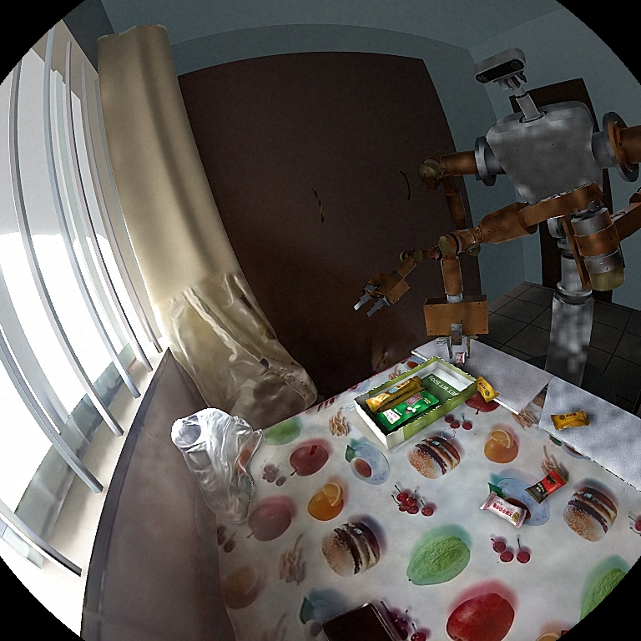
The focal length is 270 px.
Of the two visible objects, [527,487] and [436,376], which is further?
[436,376]

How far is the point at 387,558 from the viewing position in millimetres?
285

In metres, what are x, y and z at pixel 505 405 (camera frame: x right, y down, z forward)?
(0.388, 0.178, 0.466)

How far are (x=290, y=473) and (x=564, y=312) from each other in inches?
36.27

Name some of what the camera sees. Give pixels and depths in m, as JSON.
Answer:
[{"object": "clear plastic bag", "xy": [227, 491], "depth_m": 0.422}, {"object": "long gold snack stick", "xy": [399, 391], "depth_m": 0.584}, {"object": "red black snack pack", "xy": [548, 488], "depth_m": 0.261}, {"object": "green biscuit pack", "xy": [401, 414], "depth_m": 0.528}, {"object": "pink white wrapped candy", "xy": [495, 503], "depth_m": 0.287}]

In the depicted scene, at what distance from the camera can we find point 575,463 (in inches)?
10.86

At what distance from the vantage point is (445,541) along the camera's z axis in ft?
0.917

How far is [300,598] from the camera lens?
9.89 inches

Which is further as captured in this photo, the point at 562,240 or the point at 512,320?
the point at 512,320

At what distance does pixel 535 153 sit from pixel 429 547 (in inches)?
33.16

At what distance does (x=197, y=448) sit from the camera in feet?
1.352

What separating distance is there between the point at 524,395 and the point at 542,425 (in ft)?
0.308

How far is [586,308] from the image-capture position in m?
0.571

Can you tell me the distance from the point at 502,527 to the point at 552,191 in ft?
2.502

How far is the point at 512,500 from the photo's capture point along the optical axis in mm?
288

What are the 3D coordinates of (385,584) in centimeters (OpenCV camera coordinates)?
(9.0, 36.6, 24.6)

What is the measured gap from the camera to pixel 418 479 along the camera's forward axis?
40.3 centimetres

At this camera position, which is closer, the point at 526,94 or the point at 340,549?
the point at 340,549
